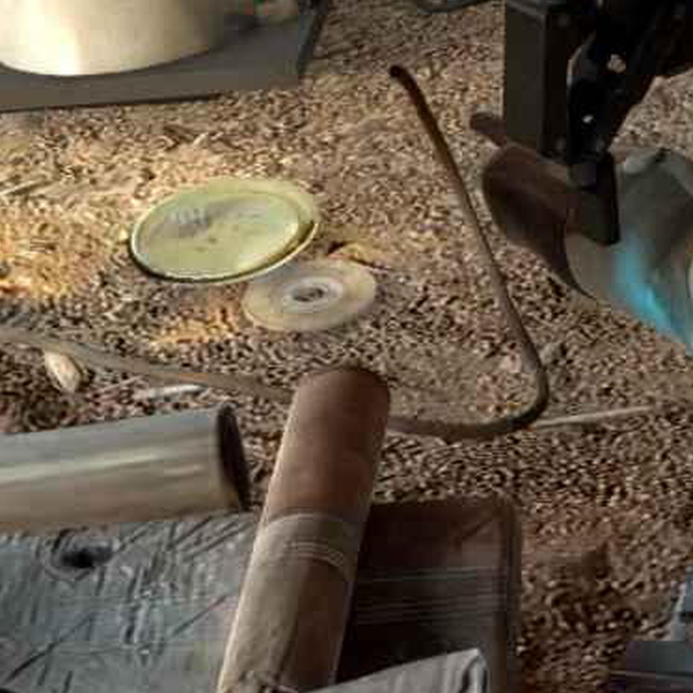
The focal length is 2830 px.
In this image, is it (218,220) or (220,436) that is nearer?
(220,436)

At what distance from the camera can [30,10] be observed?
138.7 centimetres

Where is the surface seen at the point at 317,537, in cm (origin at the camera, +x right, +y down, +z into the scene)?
(-0.9, 5.7, 84.6)

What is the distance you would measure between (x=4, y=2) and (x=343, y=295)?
272mm

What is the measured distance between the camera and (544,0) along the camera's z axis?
1031mm

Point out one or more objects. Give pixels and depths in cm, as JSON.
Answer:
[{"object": "beige-grey disc", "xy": [332, 276], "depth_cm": 126.1}, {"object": "brown grinder cord", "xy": [423, 108], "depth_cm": 119.4}, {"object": "round lid", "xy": [176, 241], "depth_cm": 129.4}]

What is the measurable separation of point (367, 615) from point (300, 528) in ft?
0.109

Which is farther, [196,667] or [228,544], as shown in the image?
[228,544]

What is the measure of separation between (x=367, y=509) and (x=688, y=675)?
0.382ft

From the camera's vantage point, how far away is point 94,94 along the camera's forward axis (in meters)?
1.379

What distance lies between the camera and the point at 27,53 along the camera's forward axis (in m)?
1.395

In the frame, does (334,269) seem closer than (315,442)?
No

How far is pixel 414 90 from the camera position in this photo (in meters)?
1.185

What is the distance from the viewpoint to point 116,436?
3.346ft

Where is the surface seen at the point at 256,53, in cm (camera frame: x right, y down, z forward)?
(-4.4, -14.3, 137.7)

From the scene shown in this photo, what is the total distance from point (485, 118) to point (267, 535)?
459mm

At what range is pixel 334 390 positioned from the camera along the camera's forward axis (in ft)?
3.080

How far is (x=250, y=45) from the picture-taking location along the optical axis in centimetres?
138.7
